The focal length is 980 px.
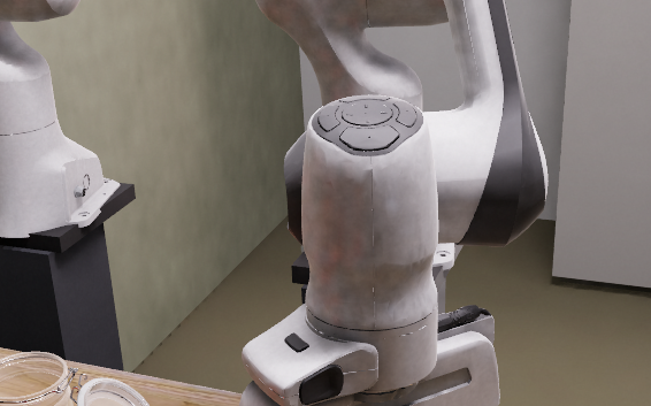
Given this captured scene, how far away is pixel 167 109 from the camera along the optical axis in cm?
272.0

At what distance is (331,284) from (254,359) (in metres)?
0.074

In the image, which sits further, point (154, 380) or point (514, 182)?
point (154, 380)

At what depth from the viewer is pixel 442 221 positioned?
27.26 inches

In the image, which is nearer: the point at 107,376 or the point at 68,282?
the point at 107,376

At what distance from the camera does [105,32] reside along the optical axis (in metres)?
2.400

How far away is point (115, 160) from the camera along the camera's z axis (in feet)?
8.147

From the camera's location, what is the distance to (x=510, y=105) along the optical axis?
0.693 m

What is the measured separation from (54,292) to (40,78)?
28.6 centimetres

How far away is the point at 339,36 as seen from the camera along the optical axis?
1.052m

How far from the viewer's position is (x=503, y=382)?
255.8cm

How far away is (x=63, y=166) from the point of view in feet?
4.270

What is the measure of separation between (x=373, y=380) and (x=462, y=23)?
254 millimetres

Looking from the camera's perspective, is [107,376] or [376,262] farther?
[107,376]

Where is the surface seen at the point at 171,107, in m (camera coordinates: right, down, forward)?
(-0.430, -0.268, 2.744)

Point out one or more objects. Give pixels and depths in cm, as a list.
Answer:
- clear jar [32, 391]: 90.5 cm

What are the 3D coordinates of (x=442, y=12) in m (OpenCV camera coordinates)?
(0.119, -0.196, 1.041)

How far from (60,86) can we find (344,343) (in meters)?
1.759
